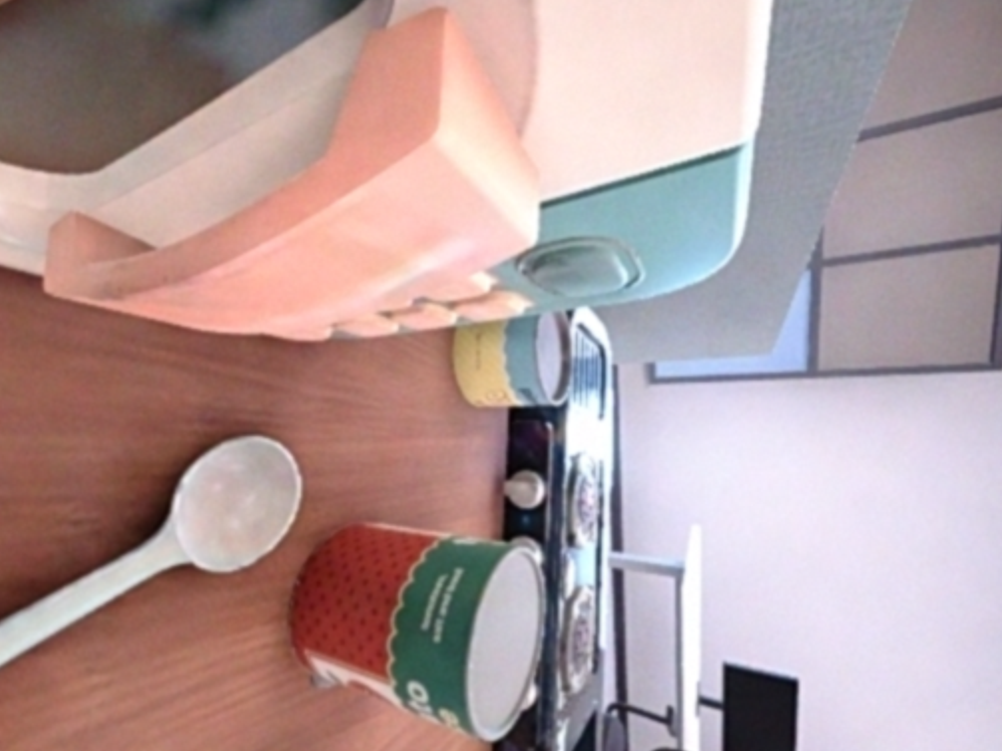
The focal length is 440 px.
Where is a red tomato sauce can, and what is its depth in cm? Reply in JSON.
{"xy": [471, 626], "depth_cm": 13.4}
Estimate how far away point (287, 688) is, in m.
0.171
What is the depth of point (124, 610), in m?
0.124
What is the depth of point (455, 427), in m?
0.275
